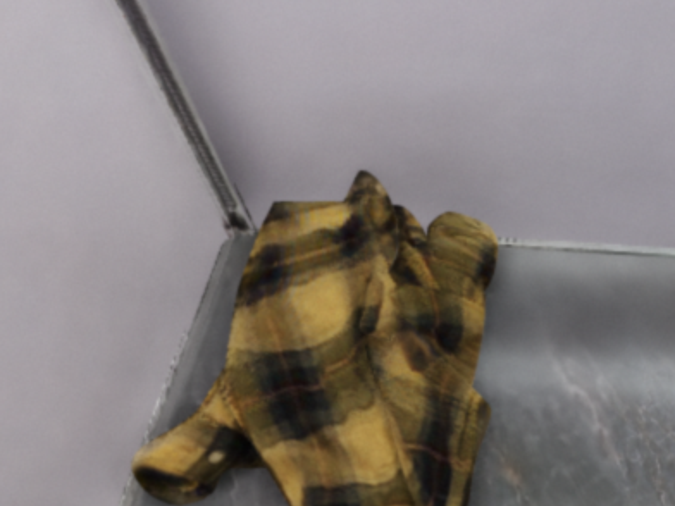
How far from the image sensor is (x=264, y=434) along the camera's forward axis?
1.478ft

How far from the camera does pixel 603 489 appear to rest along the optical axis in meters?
0.41

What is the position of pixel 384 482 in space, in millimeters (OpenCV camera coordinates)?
(41, 198, 419)

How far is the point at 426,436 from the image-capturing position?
43.2 centimetres

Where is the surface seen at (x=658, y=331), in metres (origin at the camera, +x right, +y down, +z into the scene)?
(0.348, 0.084, 0.488)

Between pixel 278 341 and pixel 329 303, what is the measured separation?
5.6cm

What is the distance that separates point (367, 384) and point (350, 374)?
0.060 feet

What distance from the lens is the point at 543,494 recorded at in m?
0.41

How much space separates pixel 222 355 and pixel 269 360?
0.11 meters

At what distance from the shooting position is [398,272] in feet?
1.69

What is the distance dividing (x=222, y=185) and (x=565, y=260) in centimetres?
40.2

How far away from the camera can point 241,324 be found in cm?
49.1

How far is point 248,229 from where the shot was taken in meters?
0.69

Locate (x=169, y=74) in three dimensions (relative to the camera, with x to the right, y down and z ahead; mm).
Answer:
(-141, -155, 522)

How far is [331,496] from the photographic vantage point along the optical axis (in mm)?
414

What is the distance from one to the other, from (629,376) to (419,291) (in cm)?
23.6

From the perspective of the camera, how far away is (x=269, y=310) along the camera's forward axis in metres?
0.48
